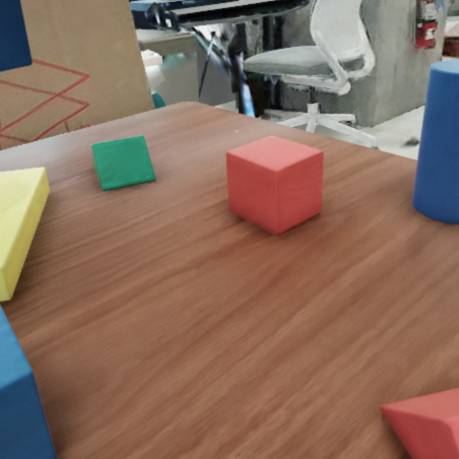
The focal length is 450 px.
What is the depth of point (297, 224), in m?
0.192
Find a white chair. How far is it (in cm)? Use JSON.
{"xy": [327, 52], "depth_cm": 190.1}
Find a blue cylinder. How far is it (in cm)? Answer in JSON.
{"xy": [456, 185], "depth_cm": 17.6}
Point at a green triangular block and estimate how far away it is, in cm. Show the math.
Position in the image: (124, 162)
Endpoints: (93, 168), (150, 157)
Apparent size = sqrt((150 - 93)**2 + (168 - 157)**2) = 58 px
Actual size ~ 3.1 cm
Depth = focal length * actual size / apparent size = 450 * 3.1 / 58 = 24.1 cm
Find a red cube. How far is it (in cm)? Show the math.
Position in the image: (278, 184)
Endpoints: (227, 183), (321, 187)
Apparent size = sqrt((321 - 227)**2 + (187 - 183)**2) = 94 px
Actual size ~ 4.0 cm
Depth = focal length * actual size / apparent size = 450 * 4.0 / 94 = 19.1 cm
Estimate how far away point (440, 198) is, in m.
0.182
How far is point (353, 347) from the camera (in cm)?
12.9
